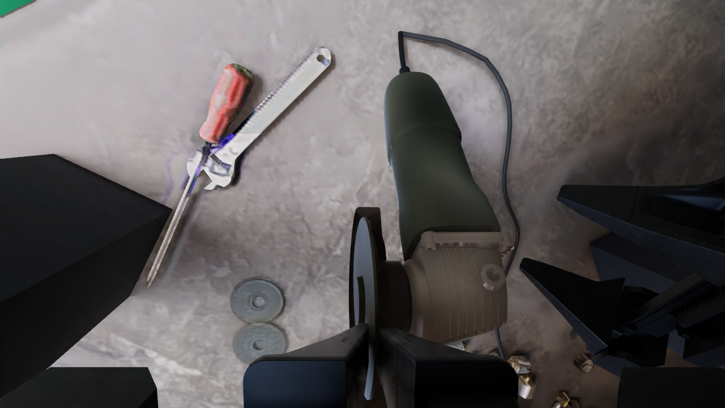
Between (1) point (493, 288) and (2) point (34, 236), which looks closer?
(1) point (493, 288)

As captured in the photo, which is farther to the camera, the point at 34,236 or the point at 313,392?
the point at 34,236

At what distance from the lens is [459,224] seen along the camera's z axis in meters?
0.188

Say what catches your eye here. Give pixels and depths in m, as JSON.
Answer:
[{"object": "silver wrench", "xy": [303, 81], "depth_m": 0.355}, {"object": "angle grinder", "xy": [419, 133], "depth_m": 0.240}, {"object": "cutting disc", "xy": [269, 293], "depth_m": 0.428}, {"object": "black power cord", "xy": [504, 88], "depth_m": 0.374}, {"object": "red handled screwdriver", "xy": [241, 81], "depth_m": 0.332}, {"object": "lock cylinder", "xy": [529, 383], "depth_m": 0.505}]

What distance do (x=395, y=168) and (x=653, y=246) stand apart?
163mm

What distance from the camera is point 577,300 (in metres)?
0.225

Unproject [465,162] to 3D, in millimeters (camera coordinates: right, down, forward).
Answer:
(81, -32, 232)

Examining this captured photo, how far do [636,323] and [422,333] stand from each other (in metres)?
0.170

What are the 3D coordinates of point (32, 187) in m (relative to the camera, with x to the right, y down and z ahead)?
(-0.311, -0.016, 0.280)

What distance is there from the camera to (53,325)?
0.251 meters

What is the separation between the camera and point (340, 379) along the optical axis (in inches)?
3.25

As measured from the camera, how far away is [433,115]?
248 millimetres

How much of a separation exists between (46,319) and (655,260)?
2.144 feet

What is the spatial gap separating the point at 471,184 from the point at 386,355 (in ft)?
0.447

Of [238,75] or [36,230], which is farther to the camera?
[238,75]

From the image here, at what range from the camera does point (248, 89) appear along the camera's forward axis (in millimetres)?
343

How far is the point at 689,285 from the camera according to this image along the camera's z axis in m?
0.167

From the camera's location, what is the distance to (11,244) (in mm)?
215
